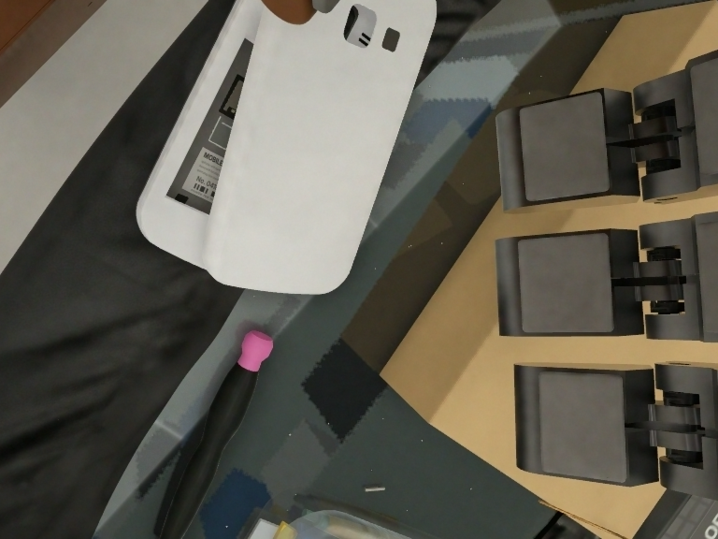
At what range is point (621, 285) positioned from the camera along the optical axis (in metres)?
0.158

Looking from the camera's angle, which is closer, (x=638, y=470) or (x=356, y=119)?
(x=638, y=470)

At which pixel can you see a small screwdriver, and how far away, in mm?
(175, 524), 223 mm

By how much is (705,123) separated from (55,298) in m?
0.197

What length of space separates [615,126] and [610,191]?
0.058ft

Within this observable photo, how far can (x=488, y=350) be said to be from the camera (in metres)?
0.219

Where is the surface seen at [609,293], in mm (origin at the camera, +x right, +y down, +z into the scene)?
(65, 6, 150)

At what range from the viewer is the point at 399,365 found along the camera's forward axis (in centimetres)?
24.7

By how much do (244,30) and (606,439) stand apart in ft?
0.527

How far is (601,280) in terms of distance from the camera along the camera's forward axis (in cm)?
15.1

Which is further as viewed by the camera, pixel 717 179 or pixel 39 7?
pixel 39 7

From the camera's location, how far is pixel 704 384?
140mm

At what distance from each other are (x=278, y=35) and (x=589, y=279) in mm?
118

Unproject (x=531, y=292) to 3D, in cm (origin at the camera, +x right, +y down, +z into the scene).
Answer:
(4.8, 0.6, 15.8)

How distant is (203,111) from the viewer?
18.3cm

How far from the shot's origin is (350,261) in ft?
0.744

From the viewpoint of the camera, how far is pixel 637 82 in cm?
22.8

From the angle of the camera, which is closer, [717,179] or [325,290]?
[717,179]

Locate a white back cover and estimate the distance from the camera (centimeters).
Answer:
(302,135), 19.3 centimeters
